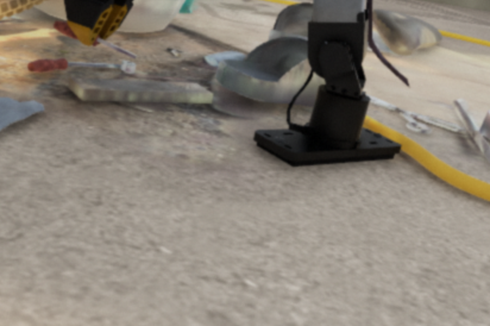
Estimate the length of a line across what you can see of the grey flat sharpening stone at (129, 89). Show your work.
Physical size ≈ 19.4 cm
Edges: (69, 88), (210, 92)
Apparent size = √((210 − 69)² + (92 − 88)²) = 141 px
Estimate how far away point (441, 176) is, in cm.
79.0
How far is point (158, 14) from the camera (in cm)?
122.9
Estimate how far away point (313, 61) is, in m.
0.754
